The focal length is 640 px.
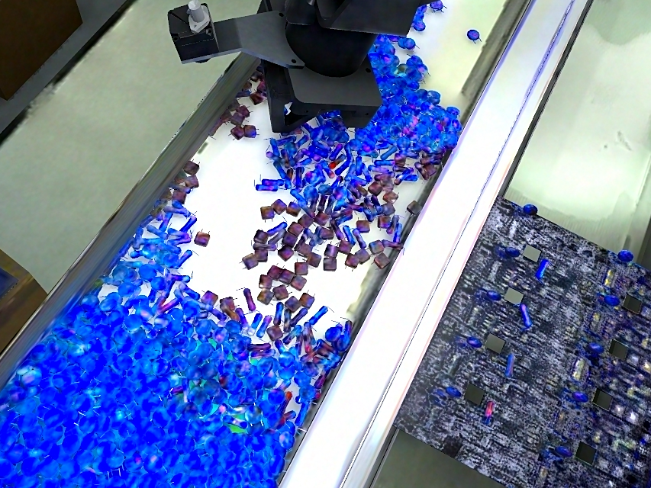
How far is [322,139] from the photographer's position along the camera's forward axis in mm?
532

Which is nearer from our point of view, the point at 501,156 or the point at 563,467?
the point at 563,467

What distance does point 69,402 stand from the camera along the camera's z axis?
0.410 metres

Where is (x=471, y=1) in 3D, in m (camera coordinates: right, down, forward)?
(0.142, -0.236, 0.623)

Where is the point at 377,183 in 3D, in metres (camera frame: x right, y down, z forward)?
(0.042, -0.049, 0.520)

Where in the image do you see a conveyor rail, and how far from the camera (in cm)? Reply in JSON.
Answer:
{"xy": [499, 131], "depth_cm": 55.8}

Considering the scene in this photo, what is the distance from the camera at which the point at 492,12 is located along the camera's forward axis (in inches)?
24.38

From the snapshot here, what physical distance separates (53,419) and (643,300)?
44.5 cm

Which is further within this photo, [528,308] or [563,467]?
[528,308]

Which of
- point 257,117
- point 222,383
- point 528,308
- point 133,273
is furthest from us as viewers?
point 257,117

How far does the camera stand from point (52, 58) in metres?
1.506

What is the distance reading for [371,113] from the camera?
17.42 inches

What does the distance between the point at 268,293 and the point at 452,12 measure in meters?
0.337

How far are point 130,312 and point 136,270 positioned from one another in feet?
0.102

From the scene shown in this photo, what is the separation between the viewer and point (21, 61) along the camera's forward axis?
1.421 m

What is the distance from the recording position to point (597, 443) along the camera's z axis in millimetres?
463

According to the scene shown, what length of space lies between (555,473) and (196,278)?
29.2 centimetres

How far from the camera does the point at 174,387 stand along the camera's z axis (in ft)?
1.418
